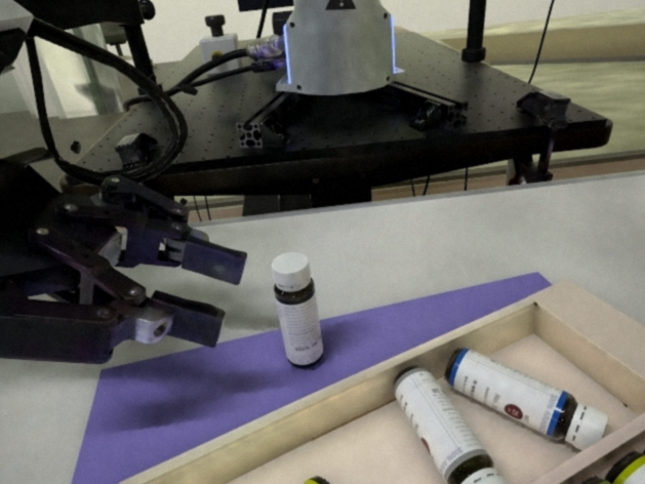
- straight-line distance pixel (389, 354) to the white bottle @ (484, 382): 7 centimetres
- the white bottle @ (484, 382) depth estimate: 24 centimetres
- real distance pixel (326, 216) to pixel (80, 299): 27 centimetres
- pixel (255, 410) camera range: 26 centimetres
